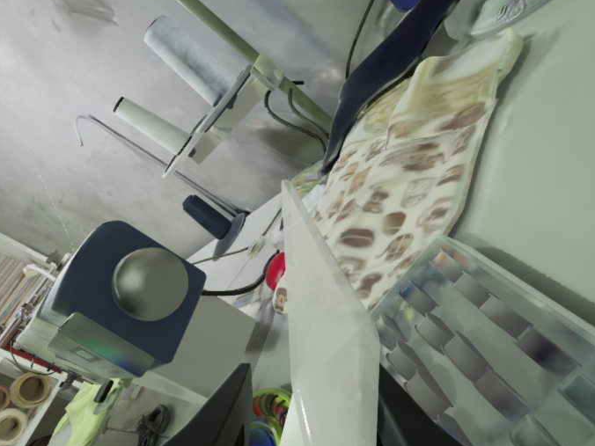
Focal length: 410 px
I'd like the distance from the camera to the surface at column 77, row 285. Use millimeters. The depth is 368 millimeters.
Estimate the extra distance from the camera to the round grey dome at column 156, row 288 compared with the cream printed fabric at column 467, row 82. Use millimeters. Around 89 millimeters deeper.
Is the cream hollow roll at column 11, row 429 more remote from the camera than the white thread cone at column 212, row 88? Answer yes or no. yes
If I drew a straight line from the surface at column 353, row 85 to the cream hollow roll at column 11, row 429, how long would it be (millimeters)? ~1410 millimeters
